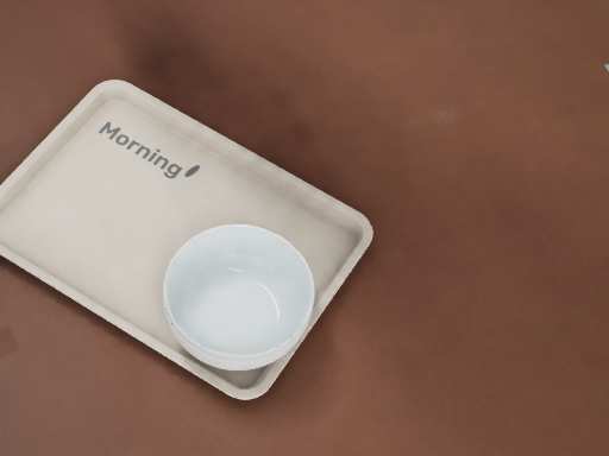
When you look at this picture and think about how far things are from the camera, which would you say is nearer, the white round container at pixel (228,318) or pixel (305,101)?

The white round container at pixel (228,318).

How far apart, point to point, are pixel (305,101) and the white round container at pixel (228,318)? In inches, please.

10.1 inches.

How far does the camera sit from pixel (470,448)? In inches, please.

36.5 inches.

